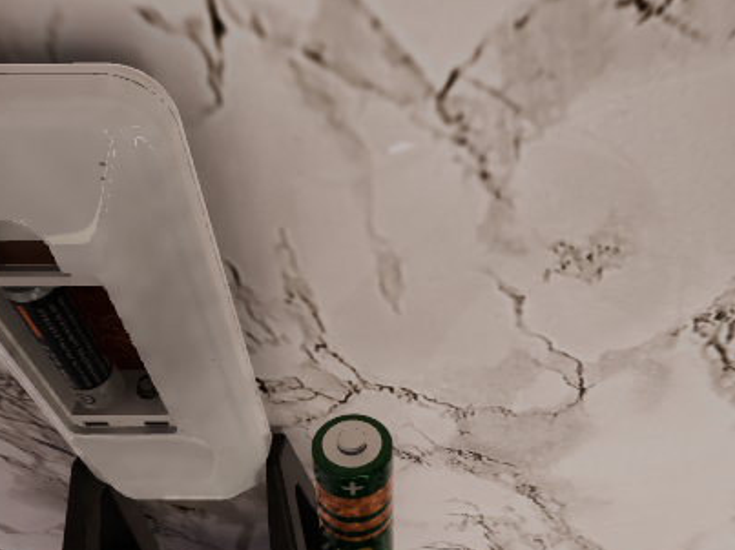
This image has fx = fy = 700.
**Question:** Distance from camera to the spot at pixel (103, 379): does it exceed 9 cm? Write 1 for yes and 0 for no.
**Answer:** 1

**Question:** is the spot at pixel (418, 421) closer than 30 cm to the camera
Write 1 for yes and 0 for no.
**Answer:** 1

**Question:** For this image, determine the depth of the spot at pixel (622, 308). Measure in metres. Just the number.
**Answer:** 0.163

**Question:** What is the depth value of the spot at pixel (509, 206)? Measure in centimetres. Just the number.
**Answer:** 14.0

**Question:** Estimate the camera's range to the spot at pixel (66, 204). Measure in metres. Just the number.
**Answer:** 0.106

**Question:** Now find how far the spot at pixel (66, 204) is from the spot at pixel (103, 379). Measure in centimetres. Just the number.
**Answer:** 5.4

